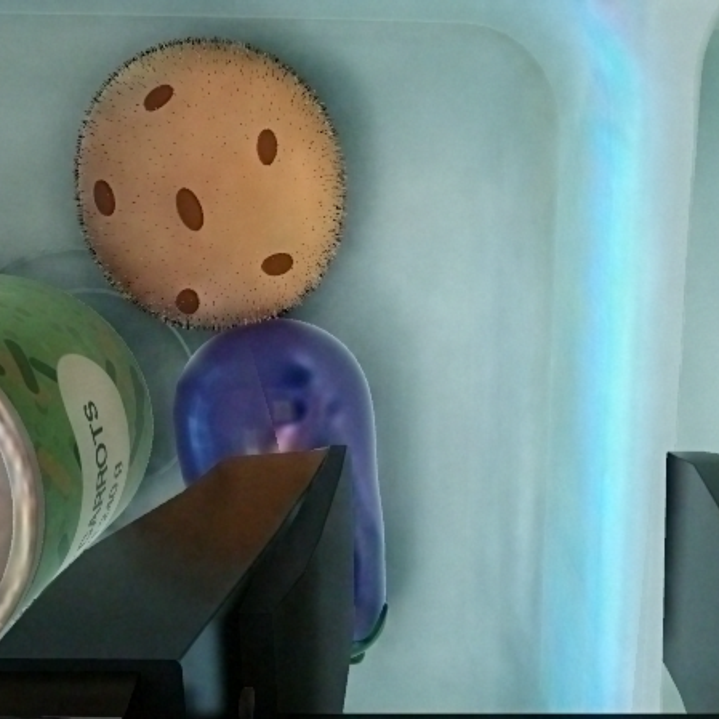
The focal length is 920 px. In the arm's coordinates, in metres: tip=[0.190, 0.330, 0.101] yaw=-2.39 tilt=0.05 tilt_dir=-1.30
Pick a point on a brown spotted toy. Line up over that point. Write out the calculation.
Brown spotted toy: pixel (250, 188)
Going straight down, the gripper lands at: (481, 378)
Gap right in the picture ~ -0.042 m
Gap up in the picture ~ 0.040 m
Picture right, in the arm's axes = (cos(yaw), sin(yaw)) = (cos(-2.39), sin(-2.39)) = (-0.731, -0.683)
Picture up, in the arm's axes = (-sin(yaw), cos(yaw)) = (0.683, -0.731)
Move = gap right * picture right + gap up * picture up = -0.042 * (-0.731, -0.683) + 0.040 * (0.683, -0.731) = (0.058, -0.001) m
Target = tip + move = (0.190, 0.330) + (0.058, -0.001) = (0.248, 0.329) m
Length of the move = sqrt(0.058**2 + (-0.001)**2) = 0.058 m
Lined up before the move (within 0.02 m)? 0.058 >= 0.02, so no
